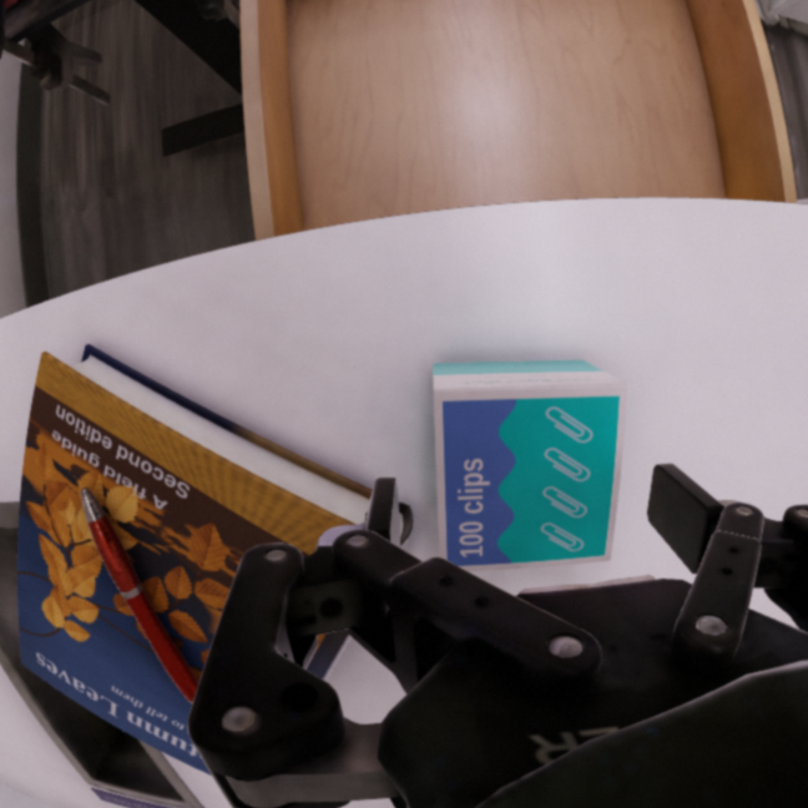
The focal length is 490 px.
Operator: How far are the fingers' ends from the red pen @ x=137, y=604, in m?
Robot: 0.191
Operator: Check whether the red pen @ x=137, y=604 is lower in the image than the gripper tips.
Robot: yes
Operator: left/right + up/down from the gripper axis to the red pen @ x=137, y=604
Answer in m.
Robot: left: 0.176, down: 0.073
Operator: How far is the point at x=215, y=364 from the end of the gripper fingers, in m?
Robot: 0.156
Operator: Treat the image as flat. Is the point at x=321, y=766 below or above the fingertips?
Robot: below
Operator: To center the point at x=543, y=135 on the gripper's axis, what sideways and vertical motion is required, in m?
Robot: right: 0.059, up: 0.185
